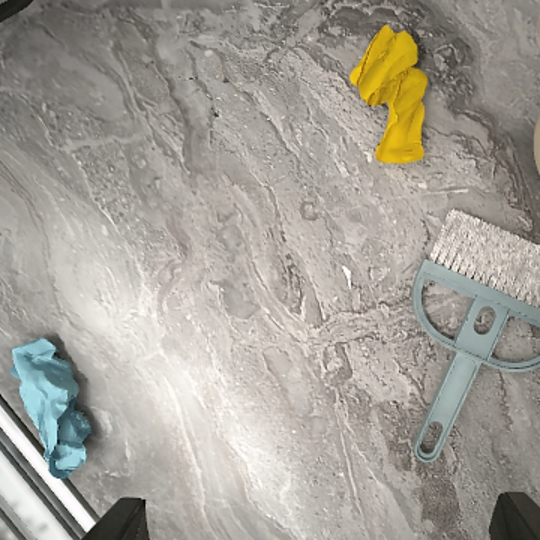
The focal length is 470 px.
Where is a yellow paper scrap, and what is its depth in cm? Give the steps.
Position in the image: (380, 68)
Endpoints: (375, 36), (415, 160)
Span in pixels = sqrt((415 - 375)^2 + (160 - 36)^2) = 130 px
Real span ≈ 8.5 cm
Depth = focal length * real span / span in pixels = 470 * 8.5 / 130 = 30.7 cm
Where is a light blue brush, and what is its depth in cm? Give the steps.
Position in the image: (456, 392)
Endpoints: (426, 461), (520, 237)
Span in pixels = sqrt((520 - 426)^2 + (461 - 237)^2) = 243 px
Real span ≈ 16.0 cm
Depth = focal length * real span / span in pixels = 470 * 16.0 / 243 = 30.9 cm
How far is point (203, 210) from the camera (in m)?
0.314
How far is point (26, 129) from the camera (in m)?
0.315
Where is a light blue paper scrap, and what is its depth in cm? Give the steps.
Position in the image: (60, 434)
Endpoints: (30, 341), (78, 466)
Span in pixels = sqrt((78 - 30)^2 + (466 - 341)^2) = 134 px
Real span ≈ 8.6 cm
Depth = focal length * real span / span in pixels = 470 * 8.6 / 134 = 30.2 cm
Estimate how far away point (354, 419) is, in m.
0.317
